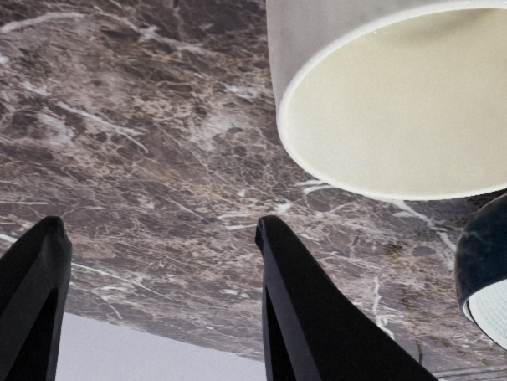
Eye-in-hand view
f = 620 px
Query: How far is point (x=253, y=253) from the end of the gripper fingers, in m? Round it.
Result: About 0.35 metres
Query: Quick one: lateral offset from the jaws to point (x=248, y=115), in m? Round it.
Result: Right 0.03 metres
Query: Along the gripper's forward direction, how far do the fingertips have left to point (x=248, y=115), in m? Round it.
Result: About 0.18 metres
